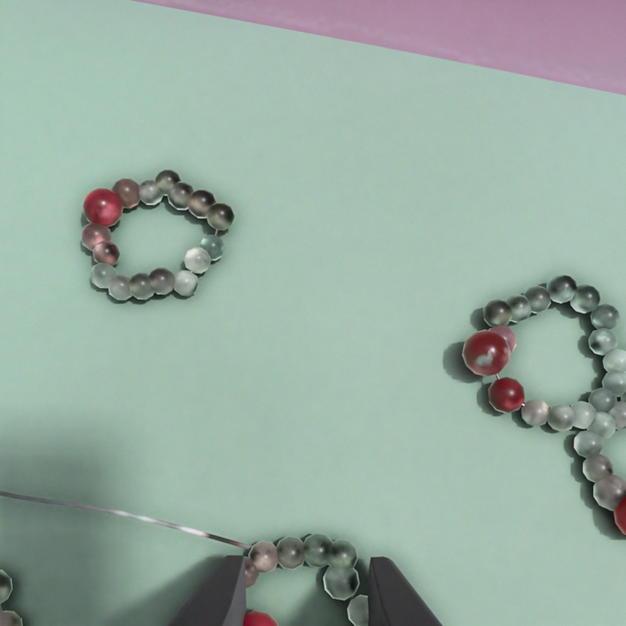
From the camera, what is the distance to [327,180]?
14.5 cm

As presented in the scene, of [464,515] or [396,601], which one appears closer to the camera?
[396,601]

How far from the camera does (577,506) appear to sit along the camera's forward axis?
0.402ft

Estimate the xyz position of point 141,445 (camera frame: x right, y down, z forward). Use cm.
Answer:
(-2.9, 2.3, 12.6)

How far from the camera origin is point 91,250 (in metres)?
0.136

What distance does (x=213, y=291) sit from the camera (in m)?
0.137

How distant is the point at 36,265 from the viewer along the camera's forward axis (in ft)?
0.454

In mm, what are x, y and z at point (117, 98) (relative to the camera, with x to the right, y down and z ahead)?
(-40, -44, 152)

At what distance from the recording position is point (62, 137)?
0.149m

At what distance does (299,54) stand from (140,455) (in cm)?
8.9

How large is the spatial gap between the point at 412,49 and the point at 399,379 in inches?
2.89

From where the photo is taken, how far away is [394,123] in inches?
5.91

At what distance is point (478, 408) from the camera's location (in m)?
0.129

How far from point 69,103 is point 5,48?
2.1 centimetres

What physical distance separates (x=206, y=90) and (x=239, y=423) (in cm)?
7.1

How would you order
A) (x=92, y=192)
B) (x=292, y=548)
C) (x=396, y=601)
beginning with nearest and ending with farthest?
(x=396, y=601)
(x=292, y=548)
(x=92, y=192)

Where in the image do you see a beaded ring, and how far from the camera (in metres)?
[342, 564], 0.113 metres

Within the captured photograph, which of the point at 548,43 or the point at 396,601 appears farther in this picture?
the point at 548,43
